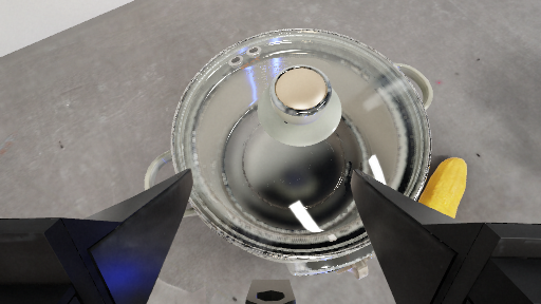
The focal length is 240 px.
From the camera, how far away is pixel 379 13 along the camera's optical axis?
461mm

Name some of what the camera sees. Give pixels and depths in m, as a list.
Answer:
- grey-green pot [358, 265]: 0.203 m

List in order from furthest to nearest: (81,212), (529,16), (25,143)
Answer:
(529,16), (25,143), (81,212)

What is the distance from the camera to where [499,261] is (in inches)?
2.20

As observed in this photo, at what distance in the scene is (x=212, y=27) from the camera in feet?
1.554

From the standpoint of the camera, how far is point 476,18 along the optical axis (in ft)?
1.446

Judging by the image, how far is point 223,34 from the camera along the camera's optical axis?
46.5 centimetres

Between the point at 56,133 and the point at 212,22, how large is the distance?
1.135 ft

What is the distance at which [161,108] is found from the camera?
1.331 feet

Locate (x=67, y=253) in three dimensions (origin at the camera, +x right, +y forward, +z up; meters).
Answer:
(-0.053, 0.062, -0.027)

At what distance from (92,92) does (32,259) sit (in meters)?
0.473

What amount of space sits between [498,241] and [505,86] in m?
0.478

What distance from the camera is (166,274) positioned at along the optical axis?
30.4cm

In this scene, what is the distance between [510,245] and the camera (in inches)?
2.19

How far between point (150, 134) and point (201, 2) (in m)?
0.318

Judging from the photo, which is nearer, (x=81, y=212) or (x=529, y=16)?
(x=81, y=212)

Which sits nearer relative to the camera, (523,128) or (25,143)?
(523,128)

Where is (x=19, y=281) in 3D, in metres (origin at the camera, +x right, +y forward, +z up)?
(-0.067, 0.063, -0.034)
